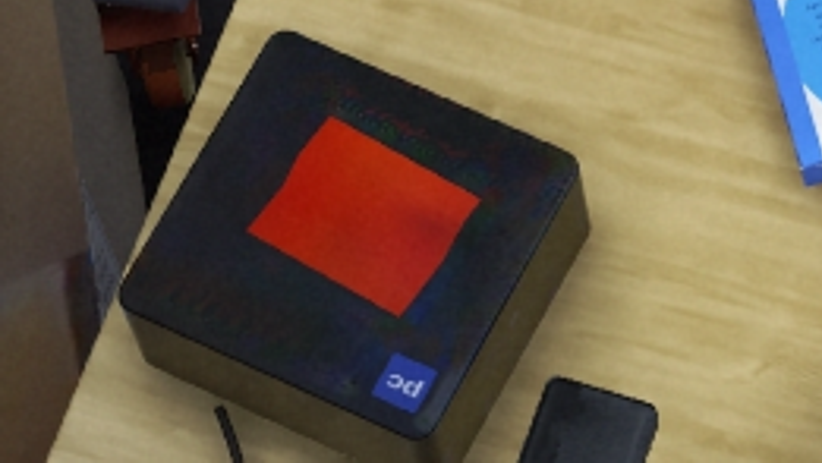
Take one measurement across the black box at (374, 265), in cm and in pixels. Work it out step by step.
Actual span ~ 12.4 cm
Opposite edges: (186, 179), (531, 338)
Span in pixels = sqrt((531 - 186)**2 + (338 - 179)**2) = 380 px
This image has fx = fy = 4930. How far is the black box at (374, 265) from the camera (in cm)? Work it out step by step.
Distance = focal length * actual span / span in pixels = 4930 * 12.4 / 380 = 160.9 cm
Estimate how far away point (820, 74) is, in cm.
165.2
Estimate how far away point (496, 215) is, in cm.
159.8
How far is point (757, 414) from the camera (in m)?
1.617
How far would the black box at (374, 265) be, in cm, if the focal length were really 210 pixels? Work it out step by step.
Distance = focal length * actual span / span in pixels = 210 * 12.4 / 380 = 6.9 cm
